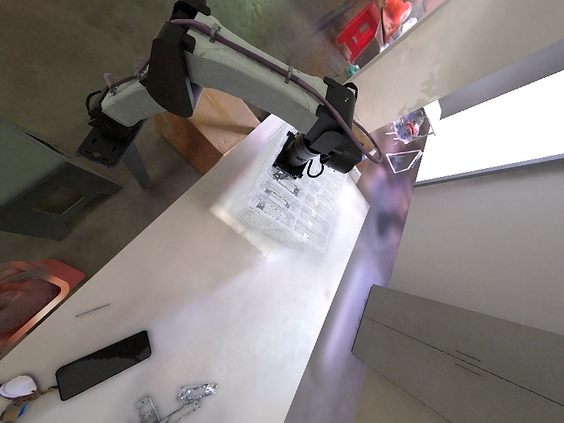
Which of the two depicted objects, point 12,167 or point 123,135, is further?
point 12,167

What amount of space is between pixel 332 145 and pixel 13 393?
31.82 inches

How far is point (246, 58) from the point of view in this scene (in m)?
0.20

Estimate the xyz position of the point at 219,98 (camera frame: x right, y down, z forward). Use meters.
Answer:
(-0.345, -0.626, 0.924)

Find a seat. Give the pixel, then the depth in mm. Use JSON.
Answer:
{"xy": [31, 161], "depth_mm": 552}

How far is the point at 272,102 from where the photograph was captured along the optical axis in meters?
0.24

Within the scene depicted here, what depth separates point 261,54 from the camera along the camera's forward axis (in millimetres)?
215

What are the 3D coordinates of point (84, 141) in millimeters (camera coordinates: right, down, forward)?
(-508, -181, 428)

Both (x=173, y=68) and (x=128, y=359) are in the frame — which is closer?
(x=173, y=68)

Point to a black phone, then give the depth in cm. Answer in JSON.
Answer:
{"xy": [71, 374], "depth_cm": 39.0}

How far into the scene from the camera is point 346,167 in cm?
35.0

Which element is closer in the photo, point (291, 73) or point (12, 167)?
point (291, 73)

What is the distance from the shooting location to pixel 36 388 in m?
0.36

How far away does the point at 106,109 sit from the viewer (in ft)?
1.11

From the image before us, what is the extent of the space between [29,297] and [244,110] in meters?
1.27

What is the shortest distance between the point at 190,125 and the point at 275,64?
2.701 feet

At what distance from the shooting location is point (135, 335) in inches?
17.94

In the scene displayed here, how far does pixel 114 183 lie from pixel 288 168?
108.1cm

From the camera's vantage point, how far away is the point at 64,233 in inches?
33.66
